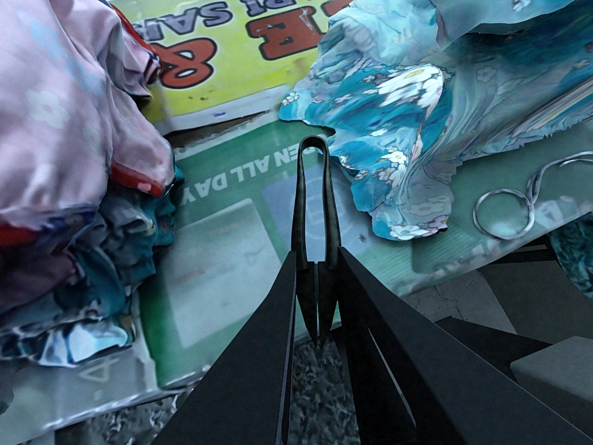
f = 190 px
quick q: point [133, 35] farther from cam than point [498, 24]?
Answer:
yes
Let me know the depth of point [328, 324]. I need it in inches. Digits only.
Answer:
3.2
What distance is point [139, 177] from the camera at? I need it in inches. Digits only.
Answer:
6.2
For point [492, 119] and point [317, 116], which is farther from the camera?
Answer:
point [317, 116]
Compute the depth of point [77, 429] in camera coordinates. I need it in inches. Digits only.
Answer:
31.2
